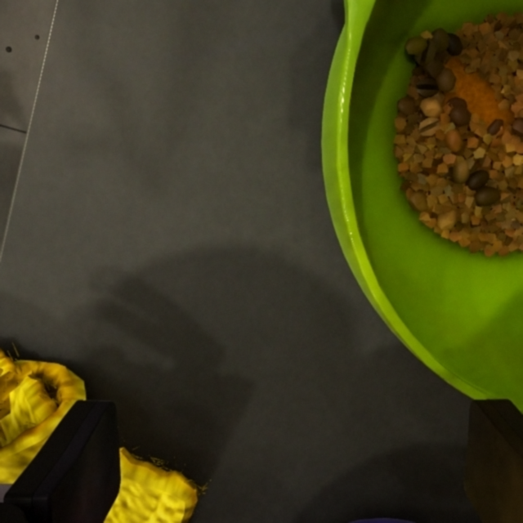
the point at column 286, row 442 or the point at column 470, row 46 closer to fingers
The point at column 286, row 442.

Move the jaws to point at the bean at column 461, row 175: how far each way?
0.077 m to the right; 0.048 m up.

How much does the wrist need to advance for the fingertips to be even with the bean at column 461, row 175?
0.123 m.

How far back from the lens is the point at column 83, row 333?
0.259 m.

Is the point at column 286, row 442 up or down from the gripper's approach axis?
Down.

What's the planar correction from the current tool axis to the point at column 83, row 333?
0.083 m to the left; 0.020 m down.

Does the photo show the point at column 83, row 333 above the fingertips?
Yes.

